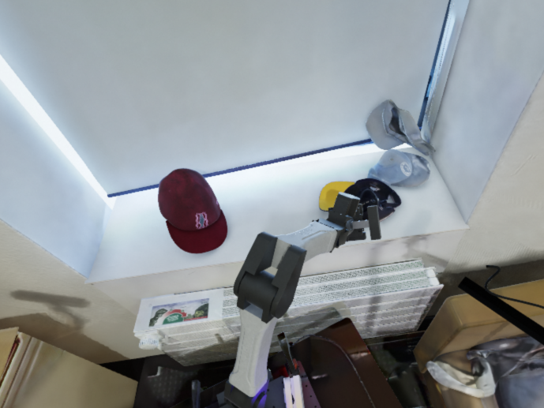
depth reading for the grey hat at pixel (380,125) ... 45.4in
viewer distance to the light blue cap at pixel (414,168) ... 43.4in
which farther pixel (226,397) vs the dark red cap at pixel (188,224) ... the dark red cap at pixel (188,224)
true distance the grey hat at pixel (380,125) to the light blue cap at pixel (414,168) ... 8.2in
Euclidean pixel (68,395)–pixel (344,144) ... 54.6in
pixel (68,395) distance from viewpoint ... 44.8in
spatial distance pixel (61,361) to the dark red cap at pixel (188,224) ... 28.3in
